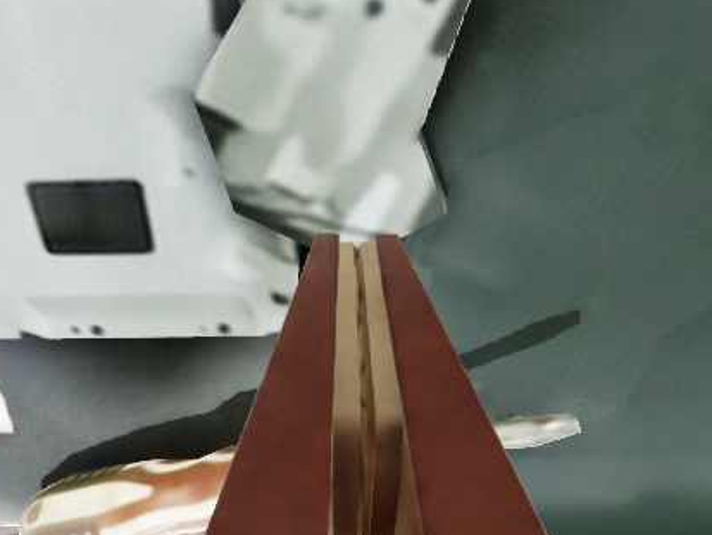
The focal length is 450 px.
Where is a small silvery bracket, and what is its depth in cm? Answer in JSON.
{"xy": [295, 114], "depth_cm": 10.1}
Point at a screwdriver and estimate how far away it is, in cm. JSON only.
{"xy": [97, 496], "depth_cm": 15.8}
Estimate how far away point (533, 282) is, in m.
0.131
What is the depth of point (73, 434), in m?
0.170
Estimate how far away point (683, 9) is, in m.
0.099
